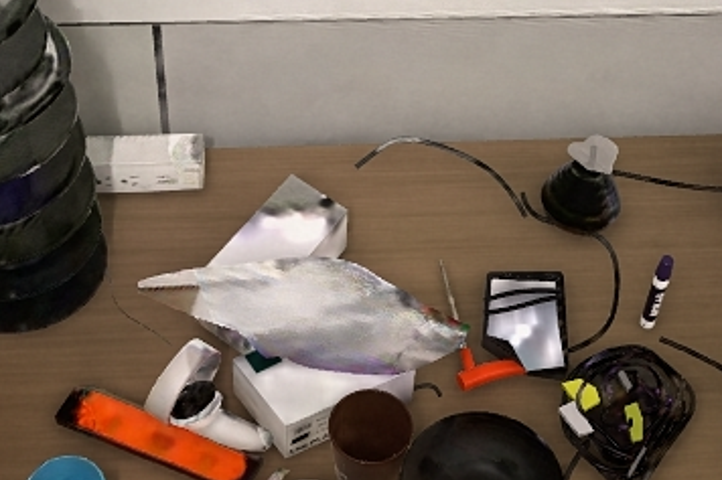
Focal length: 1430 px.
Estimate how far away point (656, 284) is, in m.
1.609
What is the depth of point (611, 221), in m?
1.746
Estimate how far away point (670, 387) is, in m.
1.616
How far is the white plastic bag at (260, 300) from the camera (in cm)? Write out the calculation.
Physical size ≈ 34.3 cm
Edges: (148, 278), (464, 341)
Size in the image = √((464 − 148)² + (341 − 278)²) = 322 px
Depth = focal length × physical size ÷ size in the image = 1430 × 34.3 ÷ 322 = 152.3 cm
